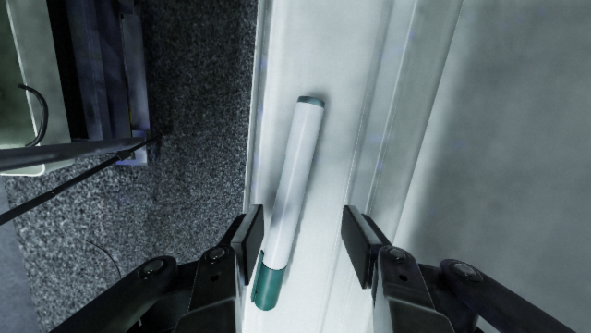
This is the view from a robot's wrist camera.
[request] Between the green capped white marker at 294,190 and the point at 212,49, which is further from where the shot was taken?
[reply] The point at 212,49
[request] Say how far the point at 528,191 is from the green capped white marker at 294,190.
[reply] Roughly 352 millimetres
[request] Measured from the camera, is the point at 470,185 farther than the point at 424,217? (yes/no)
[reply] No
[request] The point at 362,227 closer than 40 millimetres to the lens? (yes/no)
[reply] No
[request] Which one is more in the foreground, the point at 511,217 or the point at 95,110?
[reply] The point at 511,217
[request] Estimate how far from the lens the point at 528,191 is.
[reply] Roughly 242 millimetres
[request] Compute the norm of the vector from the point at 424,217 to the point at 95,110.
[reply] Roughly 962 millimetres
